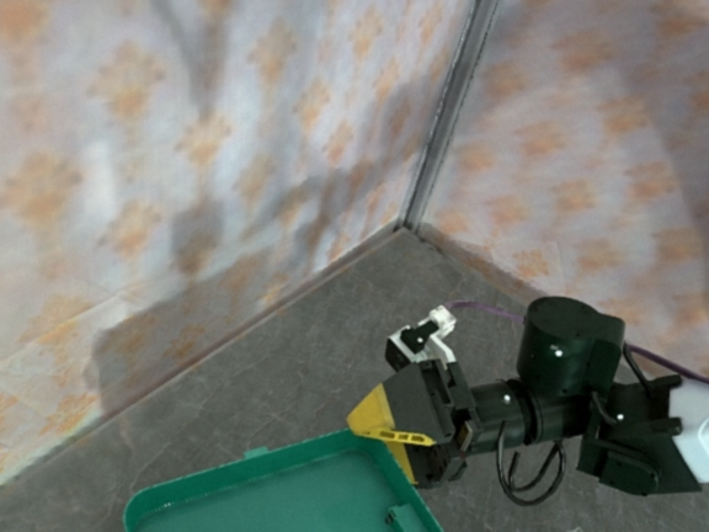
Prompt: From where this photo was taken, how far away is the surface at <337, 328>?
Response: It's roughly 726mm from the lens.

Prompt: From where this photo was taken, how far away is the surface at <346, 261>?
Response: It's roughly 886mm from the lens.

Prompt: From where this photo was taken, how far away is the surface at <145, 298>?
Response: It's roughly 508mm from the lens.

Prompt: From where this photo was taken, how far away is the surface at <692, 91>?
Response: It's roughly 685mm from the lens.

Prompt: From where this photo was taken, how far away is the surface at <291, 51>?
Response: It's roughly 485mm from the lens.

